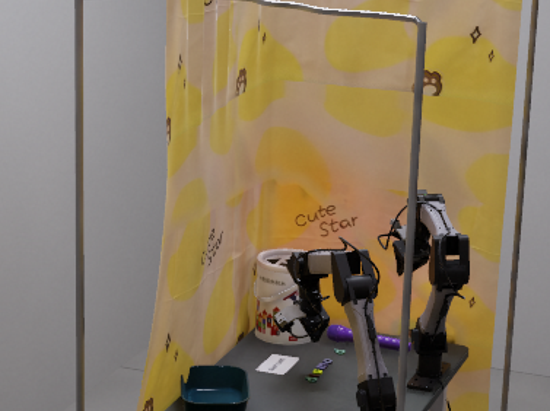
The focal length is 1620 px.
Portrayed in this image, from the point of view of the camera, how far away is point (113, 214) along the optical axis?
6.089m

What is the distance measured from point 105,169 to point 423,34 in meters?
2.919

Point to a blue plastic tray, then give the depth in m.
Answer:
(212, 400), 4.086 m

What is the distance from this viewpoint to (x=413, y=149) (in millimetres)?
3281

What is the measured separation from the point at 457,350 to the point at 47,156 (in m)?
1.746

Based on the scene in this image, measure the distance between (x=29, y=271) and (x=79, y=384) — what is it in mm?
1881

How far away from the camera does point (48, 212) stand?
559.6 centimetres

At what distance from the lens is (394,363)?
14.367ft

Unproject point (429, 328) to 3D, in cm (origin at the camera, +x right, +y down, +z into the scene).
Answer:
(40.0, 31.9, 419.4)

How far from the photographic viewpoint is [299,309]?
4.217 metres

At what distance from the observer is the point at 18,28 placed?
206.40 inches

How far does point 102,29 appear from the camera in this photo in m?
5.821

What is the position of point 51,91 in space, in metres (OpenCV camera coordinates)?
(-0.752, -0.386, 5.510)

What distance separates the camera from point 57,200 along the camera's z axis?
564.8 centimetres
